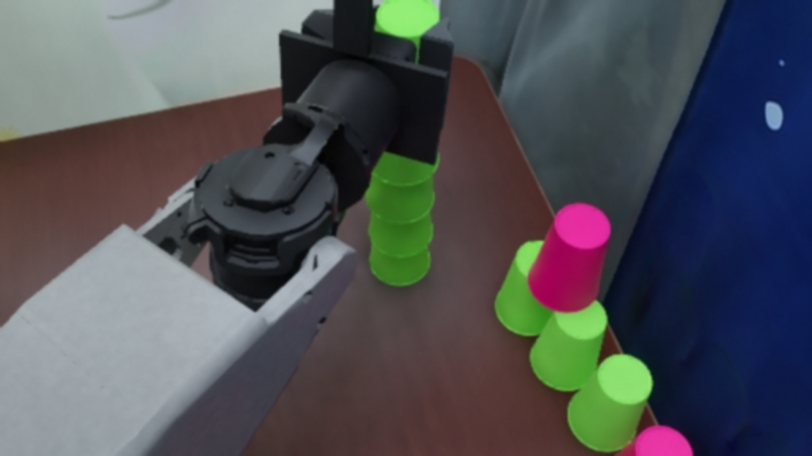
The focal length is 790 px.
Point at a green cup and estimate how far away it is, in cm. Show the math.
Position in the image: (413, 265)
Endpoints: (369, 266), (429, 266)
Apparent span = 429 − 369 = 60 px
True span ≈ 5.8 cm
Distance from the camera = focal length × true span ÷ apparent span = 790 × 5.8 ÷ 60 = 76.4 cm
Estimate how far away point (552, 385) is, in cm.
69.7
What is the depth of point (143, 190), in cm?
81.9
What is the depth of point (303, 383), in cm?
69.8
